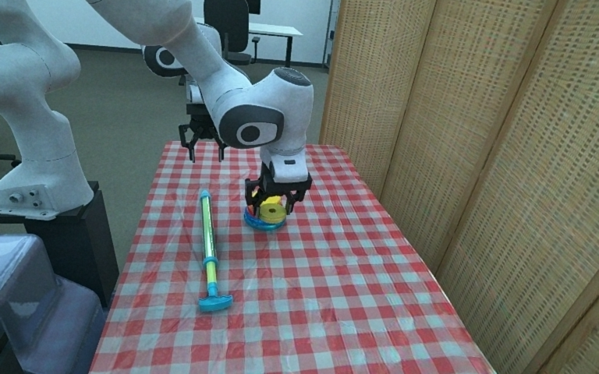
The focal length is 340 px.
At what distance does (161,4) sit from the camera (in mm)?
398

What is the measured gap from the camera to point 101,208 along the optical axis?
3.243 ft

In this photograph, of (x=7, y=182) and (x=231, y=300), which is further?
(x=7, y=182)

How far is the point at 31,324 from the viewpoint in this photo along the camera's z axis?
730 millimetres

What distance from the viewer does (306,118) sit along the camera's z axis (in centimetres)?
61.0

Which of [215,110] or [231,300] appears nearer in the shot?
[215,110]

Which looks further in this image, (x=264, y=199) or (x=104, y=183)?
(x=104, y=183)

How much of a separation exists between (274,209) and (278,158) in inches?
8.00

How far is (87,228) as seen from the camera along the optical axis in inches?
35.19

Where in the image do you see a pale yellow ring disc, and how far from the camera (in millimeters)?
(275, 213), 793 millimeters

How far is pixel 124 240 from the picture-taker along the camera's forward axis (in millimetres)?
1836

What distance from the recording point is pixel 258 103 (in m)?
0.559

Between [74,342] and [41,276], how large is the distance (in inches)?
6.79

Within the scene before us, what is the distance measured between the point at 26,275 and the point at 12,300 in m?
0.062

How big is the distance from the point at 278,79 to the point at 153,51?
36.9cm

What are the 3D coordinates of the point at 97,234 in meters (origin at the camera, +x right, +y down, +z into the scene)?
(-0.569, 0.133, 0.965)

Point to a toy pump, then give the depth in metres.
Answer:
[211,263], 0.754 metres

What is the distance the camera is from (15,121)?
2.389 feet

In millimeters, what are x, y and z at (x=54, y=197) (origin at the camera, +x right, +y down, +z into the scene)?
(-594, 26, 830)
